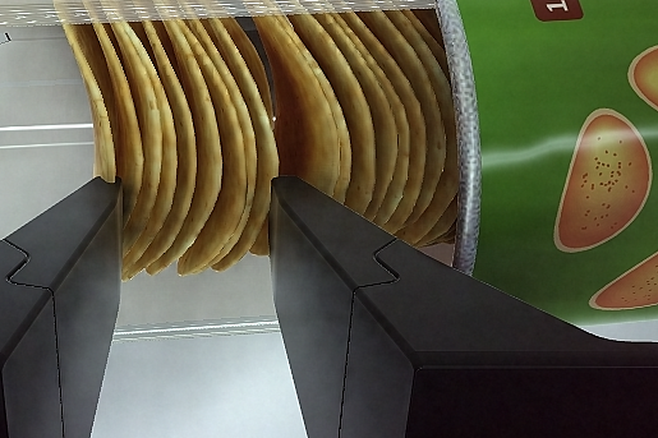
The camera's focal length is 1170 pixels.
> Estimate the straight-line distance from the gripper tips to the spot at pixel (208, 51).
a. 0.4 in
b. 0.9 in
b. 0.9 in
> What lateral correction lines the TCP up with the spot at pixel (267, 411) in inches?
0.7 in right
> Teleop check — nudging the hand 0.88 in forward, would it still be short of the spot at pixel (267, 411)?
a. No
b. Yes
b. Yes
